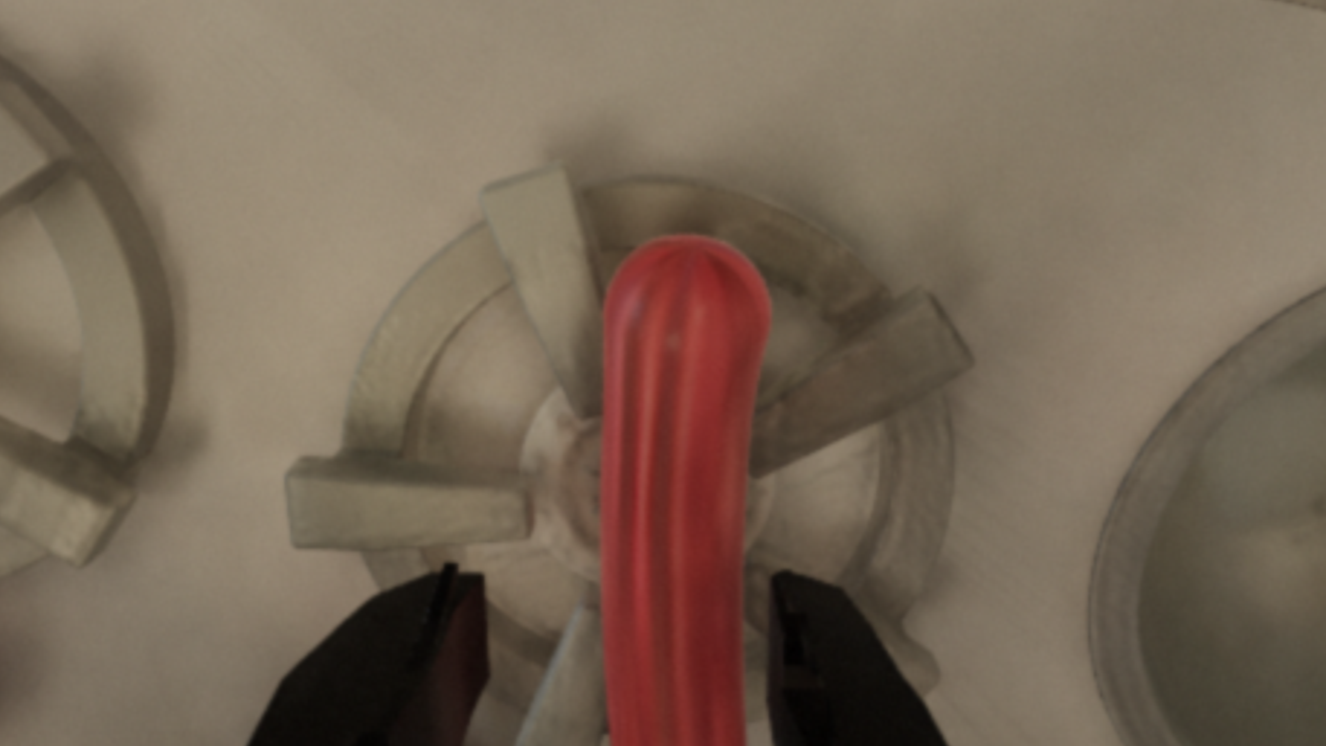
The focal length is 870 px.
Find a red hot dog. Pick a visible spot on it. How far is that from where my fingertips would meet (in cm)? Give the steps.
Where the fingertips would meet: at (626, 624), depth ≈ 14.2 cm
Red hot dog: at (674, 741), depth ≈ 15.5 cm
Ahead = object depth - fingertip depth = 15.5 - 14.2 = 1.3 cm
Right of the fingertips ≈ 0.8 cm
Down from the fingertips ≈ 2.6 cm
Straight-line distance = √(ahead² + right² + down²) = √(1.3² + 0.8² + 2.6²) = 3.0 cm
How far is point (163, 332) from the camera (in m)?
0.18
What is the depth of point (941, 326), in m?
0.16
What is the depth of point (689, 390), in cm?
13.7
